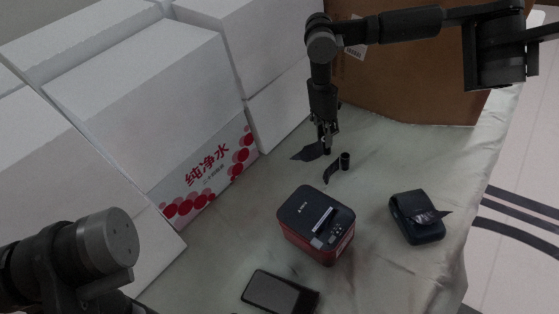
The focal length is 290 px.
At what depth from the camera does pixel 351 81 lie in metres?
0.961

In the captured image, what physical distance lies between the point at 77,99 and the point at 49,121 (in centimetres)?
12.3

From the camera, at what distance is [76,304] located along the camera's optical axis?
0.231 m

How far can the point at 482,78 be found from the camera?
524mm

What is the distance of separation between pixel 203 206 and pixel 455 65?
0.786 m

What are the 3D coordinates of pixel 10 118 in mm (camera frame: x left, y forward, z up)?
(442, 473, 63)

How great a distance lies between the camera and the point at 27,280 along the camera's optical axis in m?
0.220

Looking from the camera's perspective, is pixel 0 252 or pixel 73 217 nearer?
pixel 0 252

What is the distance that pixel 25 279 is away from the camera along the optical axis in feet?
0.721

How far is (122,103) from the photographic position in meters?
0.539

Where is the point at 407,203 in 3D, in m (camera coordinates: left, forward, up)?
(-0.308, 0.689, -0.112)

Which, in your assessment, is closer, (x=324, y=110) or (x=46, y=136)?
(x=46, y=136)

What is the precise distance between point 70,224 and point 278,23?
66.4 centimetres

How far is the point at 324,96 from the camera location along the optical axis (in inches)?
26.39

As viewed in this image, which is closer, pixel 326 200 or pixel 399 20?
pixel 399 20

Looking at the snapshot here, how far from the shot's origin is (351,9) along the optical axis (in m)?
0.791

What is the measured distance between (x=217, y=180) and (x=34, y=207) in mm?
443
